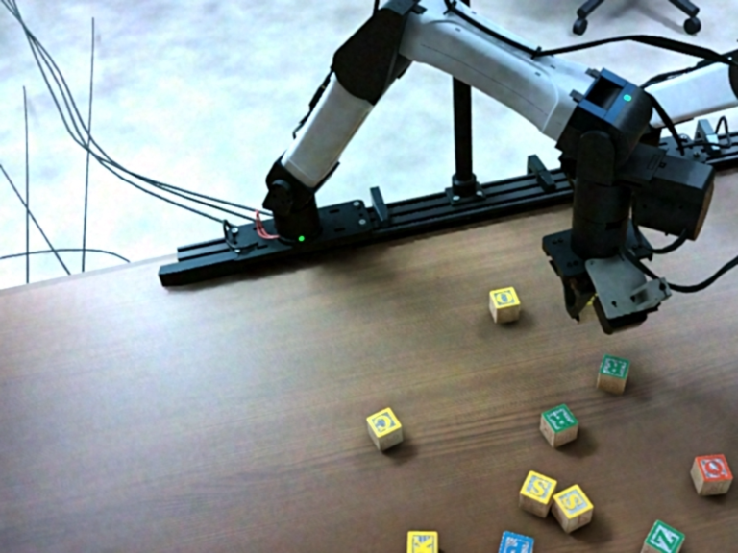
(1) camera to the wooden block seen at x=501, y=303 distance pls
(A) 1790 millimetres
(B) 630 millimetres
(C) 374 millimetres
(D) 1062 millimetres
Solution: D
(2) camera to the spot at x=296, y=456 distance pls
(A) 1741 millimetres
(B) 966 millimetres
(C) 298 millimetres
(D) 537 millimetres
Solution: B
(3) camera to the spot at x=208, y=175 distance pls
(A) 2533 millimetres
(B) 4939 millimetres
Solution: A
